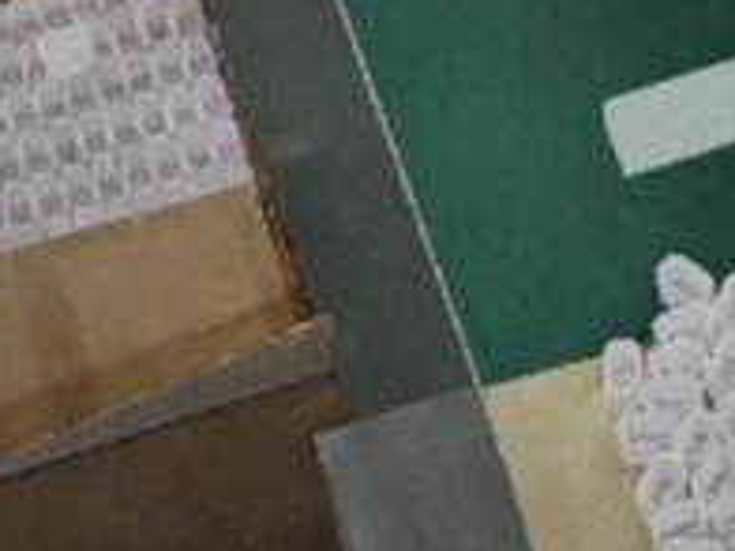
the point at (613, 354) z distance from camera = 463 centimeters
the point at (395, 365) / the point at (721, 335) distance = 95 centimeters
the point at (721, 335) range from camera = 460 centimeters
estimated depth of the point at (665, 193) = 472 centimeters
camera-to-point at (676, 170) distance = 473 centimeters
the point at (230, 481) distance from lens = 521 centimeters
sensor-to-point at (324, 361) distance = 505 centimeters
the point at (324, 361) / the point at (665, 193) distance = 46 centimeters
